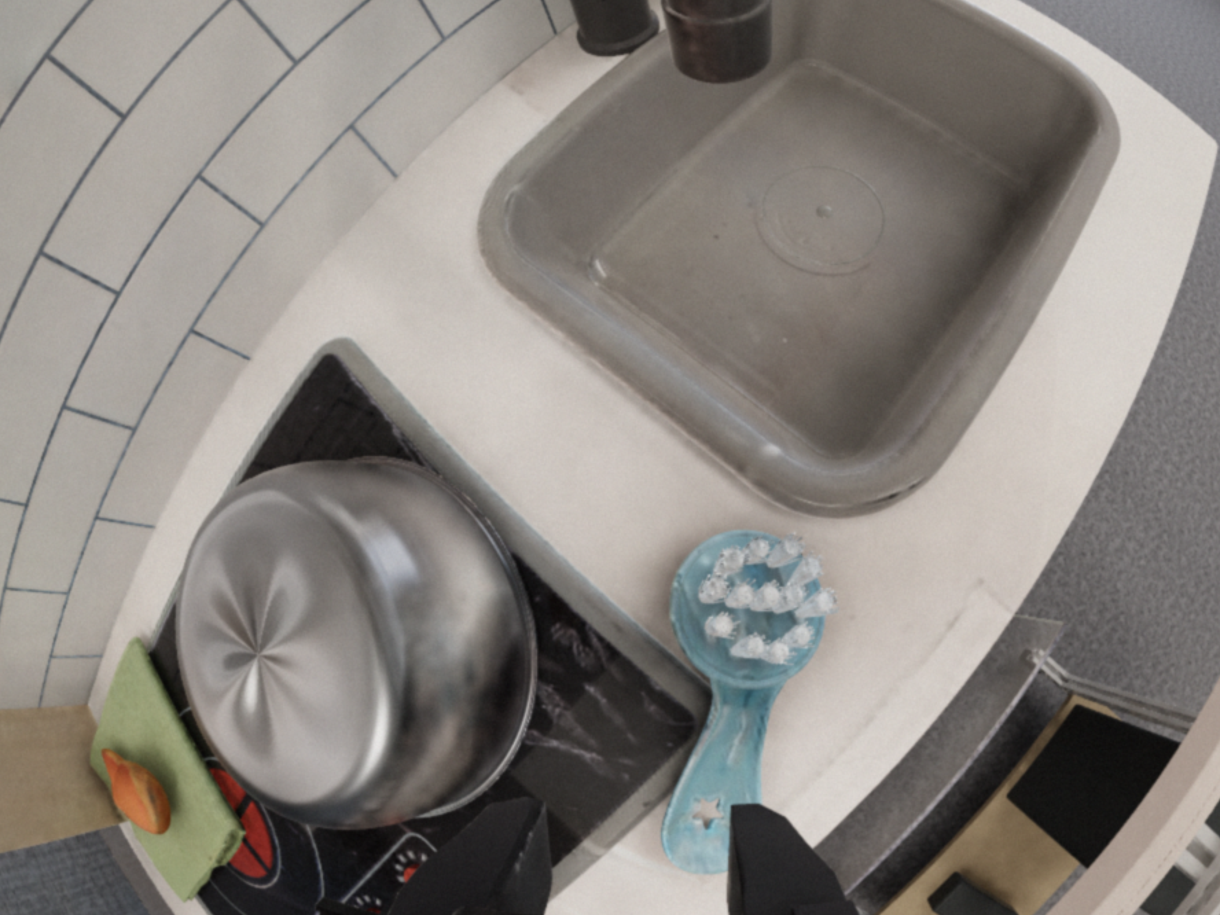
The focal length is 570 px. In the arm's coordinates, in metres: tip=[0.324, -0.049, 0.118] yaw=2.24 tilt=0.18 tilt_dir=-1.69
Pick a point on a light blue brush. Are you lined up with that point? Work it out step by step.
Light blue brush: at (728, 624)
Going straight down, the gripper lands at: (671, 778)
Gap right in the picture ≈ 0.016 m
Gap up in the picture ≈ 0.048 m
Picture right, in the arm's axes = (cos(yaw), sin(yaw)) = (cos(2.24), sin(2.24)) = (-0.620, 0.784)
Picture up, in the arm's axes = (-sin(yaw), cos(yaw)) = (-0.784, -0.620)
Move = gap right · picture right + gap up · picture up = 0.016 · (-0.620, 0.784) + 0.048 · (-0.784, -0.620) = (-0.048, -0.017) m
Target = tip + move = (0.324, -0.049) + (-0.048, -0.017) = (0.276, -0.066) m
Distance to move = √((-0.048)² + (-0.017)²) = 0.051 m
Lined up (within 0.02 m)? 0.051 ≥ 0.02, so no
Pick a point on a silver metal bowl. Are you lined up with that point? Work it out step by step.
Silver metal bowl: at (388, 596)
Going straight down, the gripper lands at: (671, 778)
Gap right in the picture ≈ -0.057 m
Gap up in the picture ≈ 0.052 m
Picture right, in the arm's axes = (cos(yaw), sin(yaw)) = (cos(2.24), sin(2.24)) = (-0.620, 0.784)
Picture up, in the arm's axes = (-sin(yaw), cos(yaw)) = (-0.784, -0.620)
Move = gap right · picture right + gap up · picture up = -0.057 · (-0.620, 0.784) + 0.052 · (-0.784, -0.620) = (-0.005, -0.077) m
Target = tip + move = (0.324, -0.049) + (-0.005, -0.077) = (0.319, -0.126) m
Distance to move = √((-0.005)² + (-0.077)²) = 0.077 m
Lined up (within 0.02 m)? 0.077 ≥ 0.02, so no
